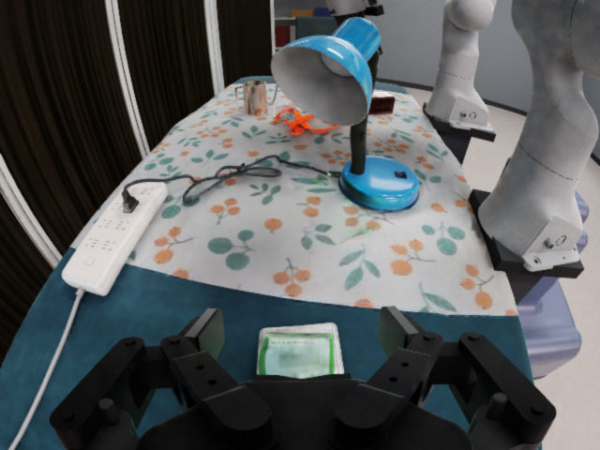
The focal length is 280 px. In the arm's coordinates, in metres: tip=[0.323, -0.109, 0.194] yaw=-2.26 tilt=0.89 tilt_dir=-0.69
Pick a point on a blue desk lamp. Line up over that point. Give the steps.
Blue desk lamp: at (335, 94)
Spot straight below the gripper: (301, 374)
Offset right in the image ≈ 0.046 m
Offset up in the image ≈ 0.278 m
Image right, in the arm's axes = (cos(yaw), sin(yaw)) = (cos(-2.26), sin(-2.26)) = (-0.636, -0.772)
Image up, in the arm's axes = (-sin(yaw), cos(yaw)) = (0.772, -0.636)
Move = offset right × image right + offset up × image up = 0.046 × (-0.636, -0.772) + 0.278 × (0.772, -0.636) = (0.185, -0.212) m
Goal = tip + move = (0.323, -0.109) + (0.185, -0.212) = (0.508, -0.321) m
Distance to move = √(0.185² + (-0.212)²) = 0.281 m
Lined up before moving (within 0.02 m)? 0.281 ≥ 0.02, so no
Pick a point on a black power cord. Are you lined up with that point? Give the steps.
Black power cord: at (229, 175)
Spot straight below the gripper: (301, 374)
Offset right in the image ≈ -0.125 m
Offset up in the image ≈ 0.335 m
Image right, in the arm's axes = (cos(yaw), sin(yaw)) = (cos(-2.26), sin(-2.26)) = (-0.636, -0.772)
Image up, in the arm's axes = (-sin(yaw), cos(yaw)) = (0.772, -0.636)
Move = offset right × image right + offset up × image up = -0.125 × (-0.636, -0.772) + 0.335 × (0.772, -0.636) = (0.338, -0.117) m
Goal = tip + move = (0.323, -0.109) + (0.338, -0.117) = (0.661, -0.226) m
Distance to move = √(0.338² + (-0.117)²) = 0.358 m
Lined up (within 0.02 m)? 0.358 ≥ 0.02, so no
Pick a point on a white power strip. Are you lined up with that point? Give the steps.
White power strip: at (99, 259)
Spot straight below the gripper: (301, 374)
Offset right in the image ≈ -0.280 m
Offset up in the image ≈ 0.128 m
Image right, in the arm's axes = (cos(yaw), sin(yaw)) = (cos(-2.26), sin(-2.26)) = (-0.636, -0.772)
Image up, in the arm's axes = (-sin(yaw), cos(yaw)) = (0.772, -0.636)
Move = offset right × image right + offset up × image up = -0.280 × (-0.636, -0.772) + 0.128 × (0.772, -0.636) = (0.277, 0.135) m
Goal = tip + move = (0.323, -0.109) + (0.277, 0.135) = (0.600, 0.026) m
Distance to move = √(0.277² + 0.135²) = 0.308 m
Lined up (within 0.02 m)? 0.308 ≥ 0.02, so no
